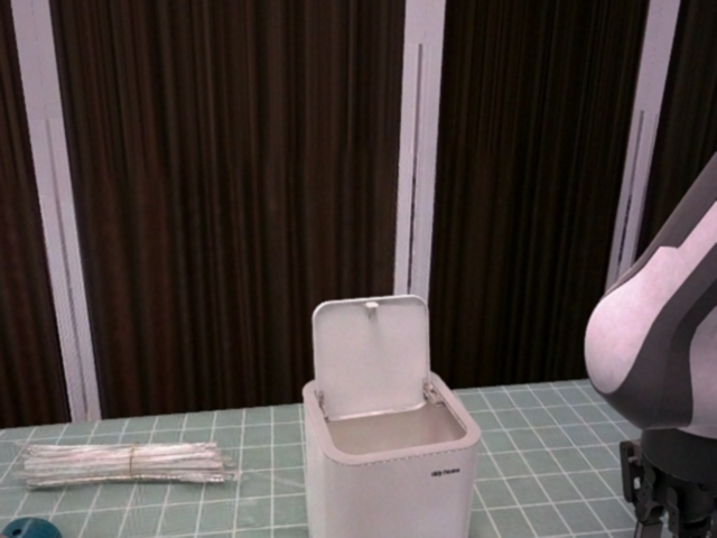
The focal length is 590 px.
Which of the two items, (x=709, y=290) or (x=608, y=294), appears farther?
(x=608, y=294)

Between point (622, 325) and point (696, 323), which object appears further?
point (622, 325)

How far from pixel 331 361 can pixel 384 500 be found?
5.47 inches

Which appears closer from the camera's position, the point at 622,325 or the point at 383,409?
the point at 622,325

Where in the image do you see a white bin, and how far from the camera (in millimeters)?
[378,388], 583 millimeters

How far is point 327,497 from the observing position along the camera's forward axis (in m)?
0.489

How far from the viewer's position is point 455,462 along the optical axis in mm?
490

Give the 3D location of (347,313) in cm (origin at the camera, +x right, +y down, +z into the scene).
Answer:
(-1.0, 4.2, 56.6)

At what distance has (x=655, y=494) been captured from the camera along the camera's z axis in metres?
0.543

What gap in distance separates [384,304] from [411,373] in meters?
0.077

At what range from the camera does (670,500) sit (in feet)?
1.686

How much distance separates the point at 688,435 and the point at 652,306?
197 millimetres

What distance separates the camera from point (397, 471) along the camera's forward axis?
477 millimetres

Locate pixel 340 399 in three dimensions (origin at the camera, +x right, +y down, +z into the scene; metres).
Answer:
(-0.018, 0.126, 0.574)

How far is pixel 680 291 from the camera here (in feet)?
1.061

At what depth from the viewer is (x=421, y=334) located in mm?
589

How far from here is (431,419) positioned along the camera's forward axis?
0.615 metres

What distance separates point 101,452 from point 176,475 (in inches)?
3.57
